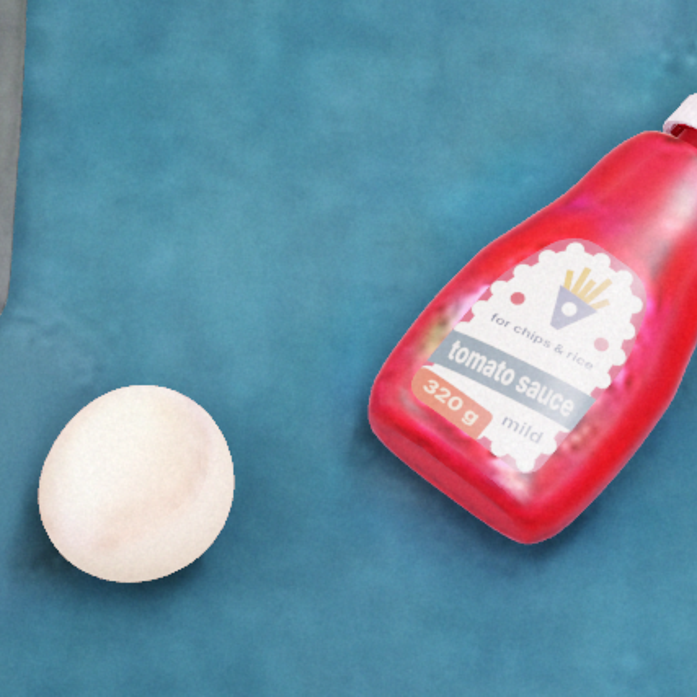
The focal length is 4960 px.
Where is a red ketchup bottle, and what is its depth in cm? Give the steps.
Location: (510, 359)
Endpoints: (489, 244), (675, 393)
Apparent size = sqrt((675 - 489)**2 + (393 - 244)**2) = 238 px
True size ~ 7.6 cm
Depth = focal length * true size / apparent size = 4960 * 7.6 / 238 = 158.4 cm
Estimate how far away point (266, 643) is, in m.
1.560
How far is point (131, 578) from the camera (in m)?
1.538
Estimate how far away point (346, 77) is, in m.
1.638
